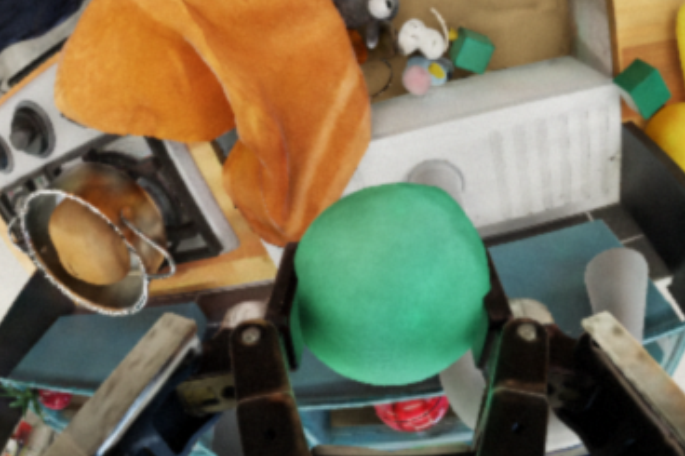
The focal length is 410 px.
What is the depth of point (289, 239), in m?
0.34
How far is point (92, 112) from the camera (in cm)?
24.8
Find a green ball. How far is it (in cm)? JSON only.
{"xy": [371, 281], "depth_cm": 9.6}
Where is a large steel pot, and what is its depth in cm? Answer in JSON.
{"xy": [108, 200], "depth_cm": 25.0}
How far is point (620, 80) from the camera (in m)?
0.26
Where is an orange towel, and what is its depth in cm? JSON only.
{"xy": [255, 41], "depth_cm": 26.1}
